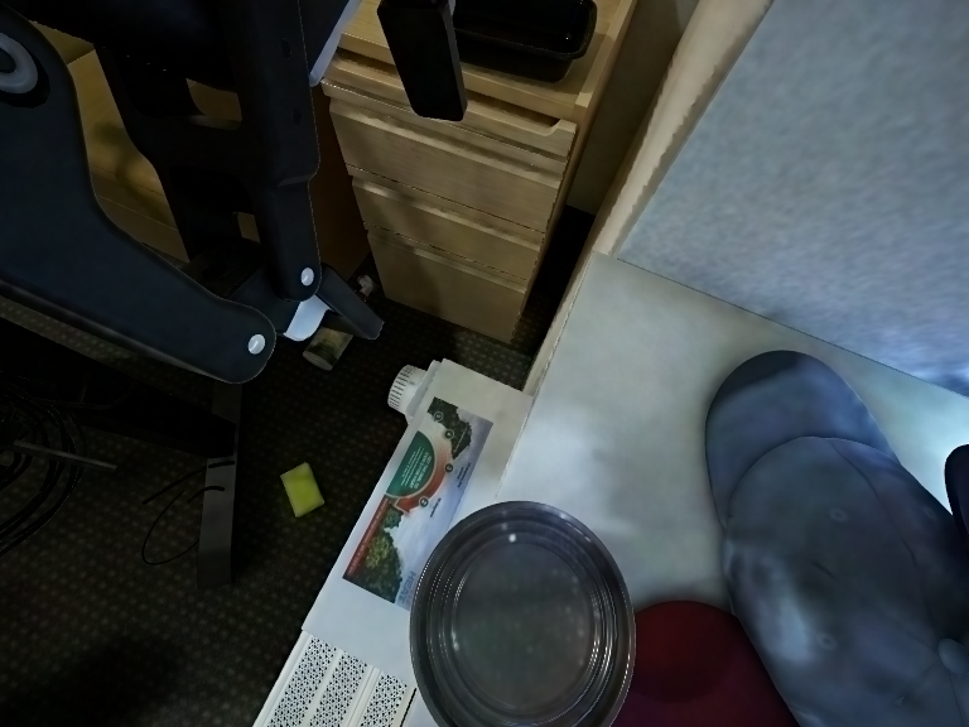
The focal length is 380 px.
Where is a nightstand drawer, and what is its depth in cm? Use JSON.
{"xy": [404, 150], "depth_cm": 61.3}
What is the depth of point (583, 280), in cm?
31.9
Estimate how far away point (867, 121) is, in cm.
19.0
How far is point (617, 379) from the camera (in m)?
0.287
